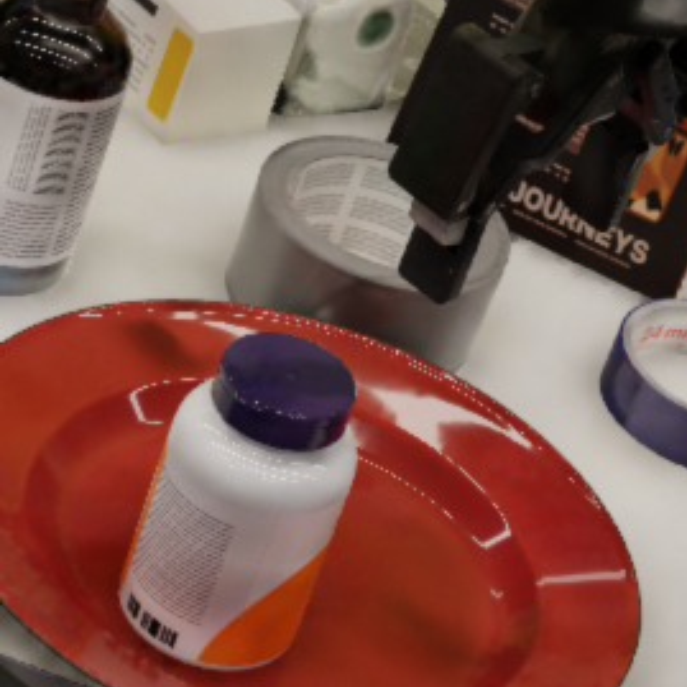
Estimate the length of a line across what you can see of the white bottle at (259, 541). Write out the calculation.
True size ≈ 6.3 cm
Edges: (145, 501), (321, 564)
Size in the image = √((321 − 145)² + (564 − 501)²) = 187 px
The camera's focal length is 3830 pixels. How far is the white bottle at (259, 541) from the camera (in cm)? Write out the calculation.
Distance from the camera = focal length × true size / size in the image = 3830 × 6.3 / 187 = 129.0 cm
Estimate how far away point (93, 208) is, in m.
1.522
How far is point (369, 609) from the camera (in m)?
1.374
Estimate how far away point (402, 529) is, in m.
1.420
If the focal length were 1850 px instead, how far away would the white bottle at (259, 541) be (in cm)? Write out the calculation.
Distance from the camera = focal length × true size / size in the image = 1850 × 6.3 / 187 = 62.3 cm
